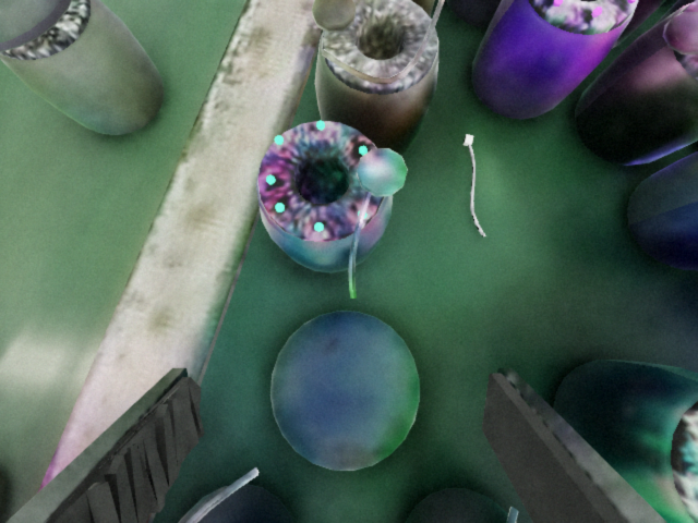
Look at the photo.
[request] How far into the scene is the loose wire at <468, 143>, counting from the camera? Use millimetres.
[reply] Estimated at 146 millimetres.
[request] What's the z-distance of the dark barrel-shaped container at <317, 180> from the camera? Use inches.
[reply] I'd say 4.1 inches.
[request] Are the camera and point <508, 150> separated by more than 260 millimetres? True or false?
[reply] False
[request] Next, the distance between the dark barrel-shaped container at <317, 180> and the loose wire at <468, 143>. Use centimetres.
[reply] Roughly 8.9 centimetres in a straight line.
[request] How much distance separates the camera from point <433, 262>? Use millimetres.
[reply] Its depth is about 137 millimetres.
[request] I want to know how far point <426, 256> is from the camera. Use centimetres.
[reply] 13.8 centimetres.
